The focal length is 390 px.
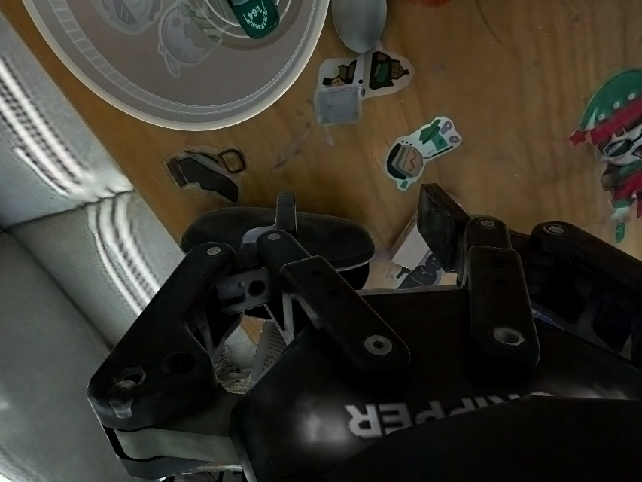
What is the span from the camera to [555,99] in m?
0.293

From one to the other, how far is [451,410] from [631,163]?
34.7 cm

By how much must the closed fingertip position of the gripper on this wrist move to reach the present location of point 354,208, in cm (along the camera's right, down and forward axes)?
(1.5, -1.3, 17.2)

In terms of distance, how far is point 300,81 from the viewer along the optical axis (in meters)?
0.287

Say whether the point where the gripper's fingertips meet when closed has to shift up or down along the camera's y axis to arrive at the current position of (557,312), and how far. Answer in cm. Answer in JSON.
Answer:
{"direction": "down", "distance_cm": 3.8}

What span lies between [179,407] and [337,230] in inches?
9.01

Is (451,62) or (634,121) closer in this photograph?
(451,62)

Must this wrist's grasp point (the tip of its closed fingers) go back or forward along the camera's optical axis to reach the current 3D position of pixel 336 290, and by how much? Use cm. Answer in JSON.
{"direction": "back", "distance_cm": 8.2}

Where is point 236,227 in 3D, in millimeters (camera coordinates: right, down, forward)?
(-64, -10, 287)

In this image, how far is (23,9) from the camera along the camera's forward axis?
0.262m

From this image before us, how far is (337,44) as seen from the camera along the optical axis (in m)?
0.273

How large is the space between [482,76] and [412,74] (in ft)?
0.163

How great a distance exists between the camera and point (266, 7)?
0.808 ft

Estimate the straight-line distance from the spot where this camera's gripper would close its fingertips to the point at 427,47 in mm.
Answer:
168

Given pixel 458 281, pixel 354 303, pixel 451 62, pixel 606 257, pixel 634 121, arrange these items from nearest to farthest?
pixel 354 303 → pixel 606 257 → pixel 458 281 → pixel 451 62 → pixel 634 121

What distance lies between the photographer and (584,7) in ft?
0.857

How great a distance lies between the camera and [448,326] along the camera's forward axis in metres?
0.089

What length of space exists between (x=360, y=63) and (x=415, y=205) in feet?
0.416

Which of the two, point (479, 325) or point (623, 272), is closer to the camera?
point (479, 325)

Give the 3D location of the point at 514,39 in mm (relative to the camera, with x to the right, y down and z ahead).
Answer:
(132, -138, 272)

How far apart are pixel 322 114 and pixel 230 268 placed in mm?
216

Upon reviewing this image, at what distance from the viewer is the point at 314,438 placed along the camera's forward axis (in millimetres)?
65

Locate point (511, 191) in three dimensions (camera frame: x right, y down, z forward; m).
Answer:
(0.159, -0.042, 0.333)

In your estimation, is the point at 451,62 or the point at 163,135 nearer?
the point at 451,62

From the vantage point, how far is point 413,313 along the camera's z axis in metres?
0.093

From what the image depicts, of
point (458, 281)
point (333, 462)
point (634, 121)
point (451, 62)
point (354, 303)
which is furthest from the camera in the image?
point (634, 121)

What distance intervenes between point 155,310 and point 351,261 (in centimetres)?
21.3
